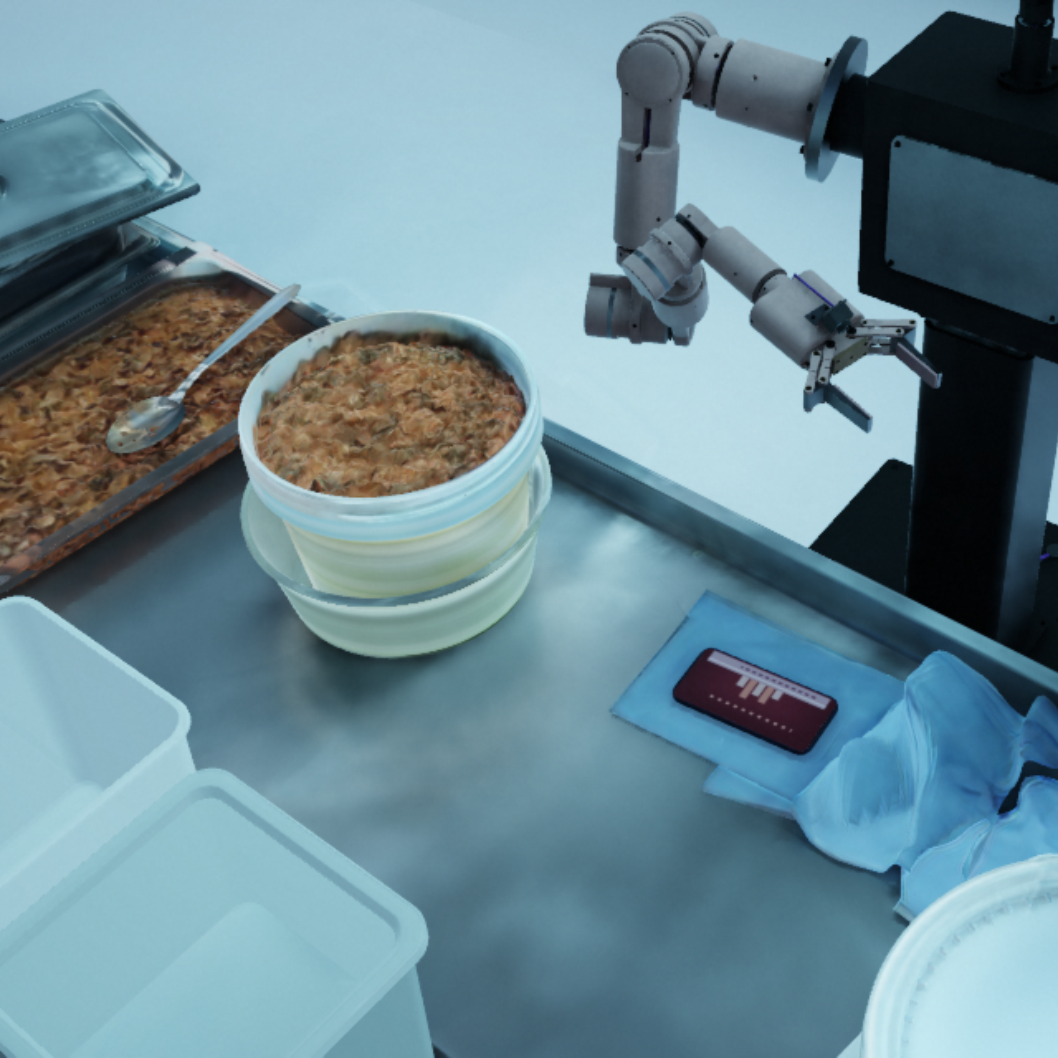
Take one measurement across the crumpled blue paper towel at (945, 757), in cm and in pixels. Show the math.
Physical span: about 14.0 cm
Endpoints: (892, 704), (998, 809)
Apparent span = sqrt((998 - 892)^2 + (809 - 704)^2) = 149 px
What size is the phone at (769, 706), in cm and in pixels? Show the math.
Physical span: about 14.4 cm
Endpoints: (686, 672), (824, 730)
Apparent span = sqrt((824 - 686)^2 + (730 - 672)^2) = 150 px
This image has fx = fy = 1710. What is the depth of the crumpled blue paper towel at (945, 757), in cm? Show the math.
Distance from the camera = focal length * physical span / apparent span = 1710 * 14.0 / 149 = 160.7 cm
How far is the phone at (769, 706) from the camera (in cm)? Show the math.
Distance from the camera = focal length * physical span / apparent span = 1710 * 14.4 / 150 = 164.2 cm
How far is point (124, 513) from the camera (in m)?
1.83
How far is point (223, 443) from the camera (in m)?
1.88
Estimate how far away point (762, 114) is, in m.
1.95
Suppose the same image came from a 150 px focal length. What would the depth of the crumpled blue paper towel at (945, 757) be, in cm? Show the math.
Distance from the camera = focal length * physical span / apparent span = 150 * 14.0 / 149 = 14.1 cm
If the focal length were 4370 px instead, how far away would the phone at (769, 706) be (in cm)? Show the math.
Distance from the camera = focal length * physical span / apparent span = 4370 * 14.4 / 150 = 419.5 cm
